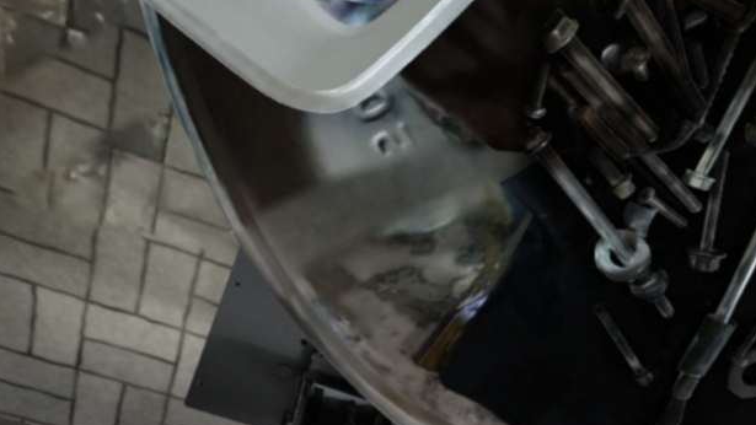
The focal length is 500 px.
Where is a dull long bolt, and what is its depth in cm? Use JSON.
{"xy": [689, 97], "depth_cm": 18.3}
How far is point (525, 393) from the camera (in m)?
0.239
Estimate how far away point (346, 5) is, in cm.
16.7
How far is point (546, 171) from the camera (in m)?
0.197
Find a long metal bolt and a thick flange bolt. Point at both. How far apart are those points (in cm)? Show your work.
Long metal bolt: pixel (638, 262), depth ≈ 20.1 cm
Thick flange bolt: pixel (551, 32), depth ≈ 16.5 cm
Difference across the image ≈ 8.9 cm
Depth difference = 20.1 - 16.5 = 3.6 cm
Straight-line distance = sqrt(difference across the image^2 + depth difference^2) = sqrt(8.9^2 + 3.6^2) = 9.6 cm
